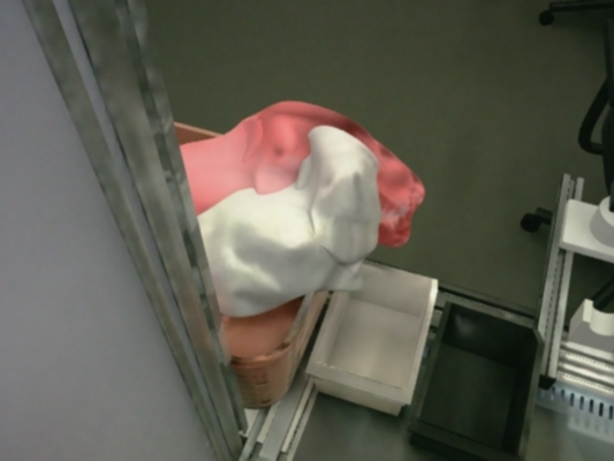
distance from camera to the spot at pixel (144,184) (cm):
30
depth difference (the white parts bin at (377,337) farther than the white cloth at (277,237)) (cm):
17
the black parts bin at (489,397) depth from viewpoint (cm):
69
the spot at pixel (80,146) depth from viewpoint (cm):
25
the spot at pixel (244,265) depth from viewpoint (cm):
57
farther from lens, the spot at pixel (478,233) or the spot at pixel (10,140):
spot at pixel (478,233)
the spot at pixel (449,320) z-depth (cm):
72
